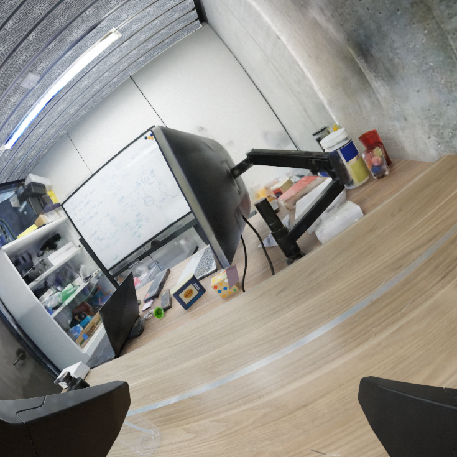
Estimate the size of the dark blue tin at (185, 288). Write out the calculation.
Physical size ≈ 8.7 cm
Endpoints: (179, 281), (196, 300)
Apparent size = √((196 - 179)² + (300 - 281)²) = 25 px
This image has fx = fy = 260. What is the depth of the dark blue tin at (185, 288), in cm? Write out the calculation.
Depth = focal length · physical size / apparent size = 260 · 8.7 / 25 = 90.5 cm
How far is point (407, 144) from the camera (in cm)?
73.5
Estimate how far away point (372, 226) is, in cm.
53.5
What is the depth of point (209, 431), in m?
0.304
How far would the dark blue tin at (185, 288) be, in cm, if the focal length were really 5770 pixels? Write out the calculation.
Depth = focal length · physical size / apparent size = 5770 · 8.7 / 25 = 2008.0 cm
